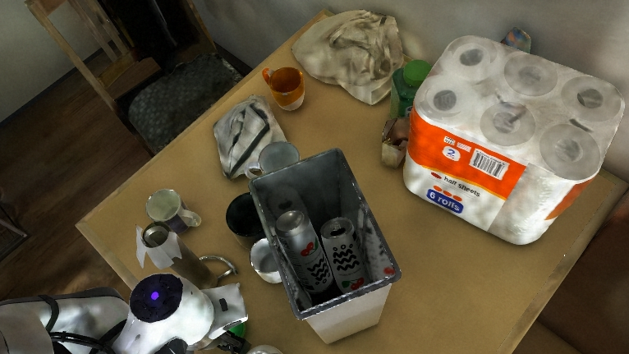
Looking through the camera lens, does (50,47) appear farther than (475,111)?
Yes

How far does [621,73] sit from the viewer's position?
872mm

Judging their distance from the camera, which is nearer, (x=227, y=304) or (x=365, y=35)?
(x=227, y=304)

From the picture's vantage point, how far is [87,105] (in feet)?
7.581

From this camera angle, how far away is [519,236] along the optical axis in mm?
944

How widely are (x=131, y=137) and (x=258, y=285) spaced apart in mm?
1456

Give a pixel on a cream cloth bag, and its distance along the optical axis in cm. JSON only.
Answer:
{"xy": [339, 56], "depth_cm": 119.5}

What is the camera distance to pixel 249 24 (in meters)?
1.867

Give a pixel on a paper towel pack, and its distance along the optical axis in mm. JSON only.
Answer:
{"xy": [476, 165], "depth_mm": 833}

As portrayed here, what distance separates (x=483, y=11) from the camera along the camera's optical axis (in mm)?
998

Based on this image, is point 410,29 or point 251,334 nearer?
point 251,334

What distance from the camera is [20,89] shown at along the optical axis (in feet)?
7.412

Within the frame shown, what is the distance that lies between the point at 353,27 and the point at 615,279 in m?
0.803

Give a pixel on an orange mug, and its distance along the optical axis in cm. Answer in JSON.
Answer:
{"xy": [288, 82], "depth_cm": 119.9}

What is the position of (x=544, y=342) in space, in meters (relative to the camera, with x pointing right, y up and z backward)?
(0.576, -0.416, -1.185)

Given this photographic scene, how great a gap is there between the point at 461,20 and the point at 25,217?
6.342 ft

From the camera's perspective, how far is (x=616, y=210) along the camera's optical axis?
949 millimetres

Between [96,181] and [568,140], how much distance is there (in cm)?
192.1

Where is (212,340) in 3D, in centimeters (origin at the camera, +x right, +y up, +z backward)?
(-16.5, -26.4, -76.4)

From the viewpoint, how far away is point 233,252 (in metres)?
1.040
